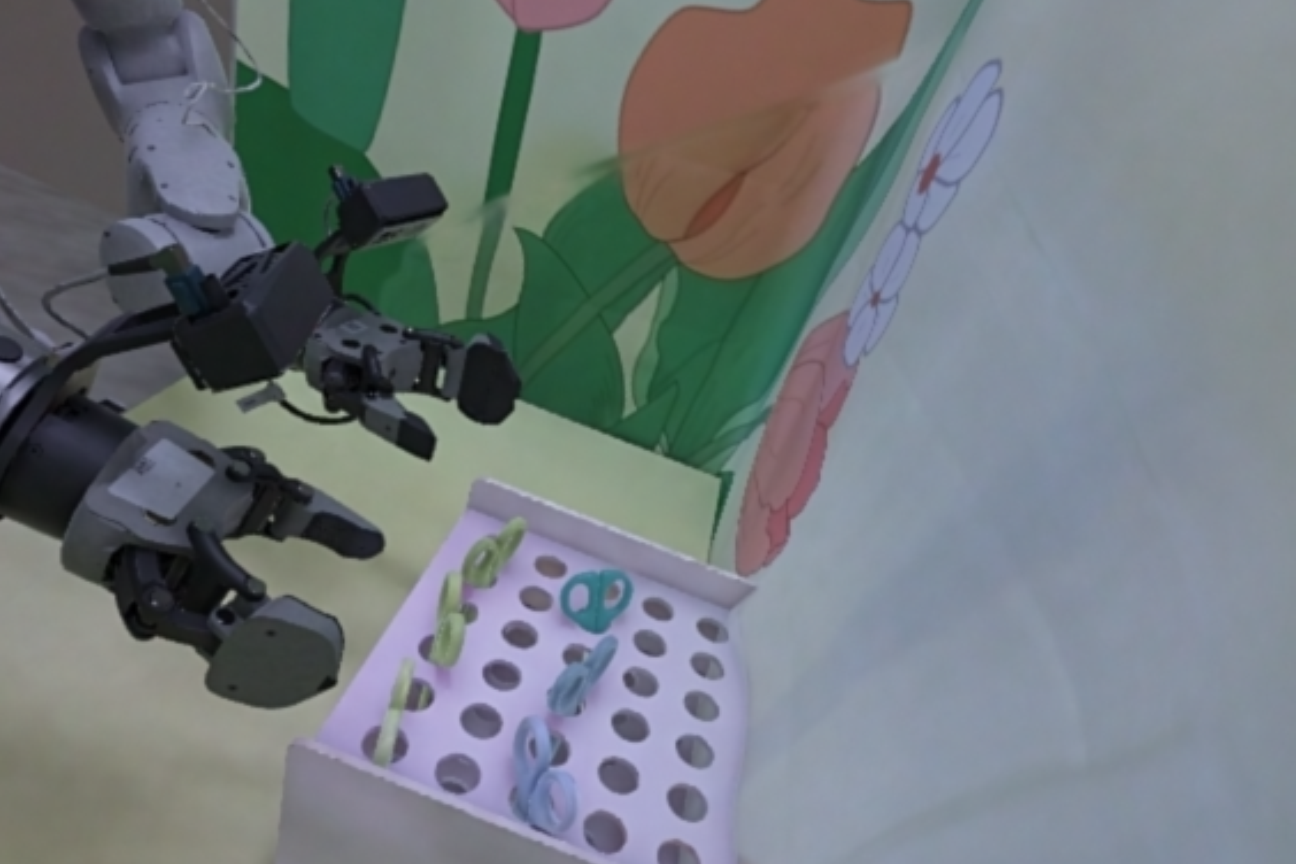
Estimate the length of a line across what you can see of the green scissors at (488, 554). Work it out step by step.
Actual span ≈ 5.8 cm
Endpoints: (467, 583), (517, 517)
Apparent span = √((517 − 467)² + (583 − 517)²) = 83 px
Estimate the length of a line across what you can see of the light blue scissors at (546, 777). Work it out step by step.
Actual span ≈ 5.1 cm
Endpoints: (546, 731), (546, 831)
Apparent span = 831 − 731 = 100 px
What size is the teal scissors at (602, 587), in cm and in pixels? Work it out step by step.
Actual span ≈ 4.7 cm
Endpoints: (573, 620), (619, 569)
Apparent span = √((619 − 573)² + (620 − 569)²) = 69 px
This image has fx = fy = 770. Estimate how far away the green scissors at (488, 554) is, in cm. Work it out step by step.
Distance = focal length × actual span / apparent span = 770 × 5.8 / 83 = 53.8 cm
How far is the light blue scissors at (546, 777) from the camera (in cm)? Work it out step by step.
Distance = focal length × actual span / apparent span = 770 × 5.1 / 100 = 39.3 cm
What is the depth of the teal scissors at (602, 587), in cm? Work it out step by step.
Distance = focal length × actual span / apparent span = 770 × 4.7 / 69 = 52.4 cm
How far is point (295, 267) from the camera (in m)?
0.286
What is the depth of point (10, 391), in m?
0.283
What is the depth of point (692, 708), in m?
0.615
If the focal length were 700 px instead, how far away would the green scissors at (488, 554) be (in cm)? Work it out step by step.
Distance = focal length × actual span / apparent span = 700 × 5.8 / 83 = 48.9 cm
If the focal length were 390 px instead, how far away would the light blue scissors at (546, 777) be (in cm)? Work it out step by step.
Distance = focal length × actual span / apparent span = 390 × 5.1 / 100 = 19.9 cm
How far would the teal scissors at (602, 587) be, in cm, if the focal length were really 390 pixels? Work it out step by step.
Distance = focal length × actual span / apparent span = 390 × 4.7 / 69 = 26.6 cm
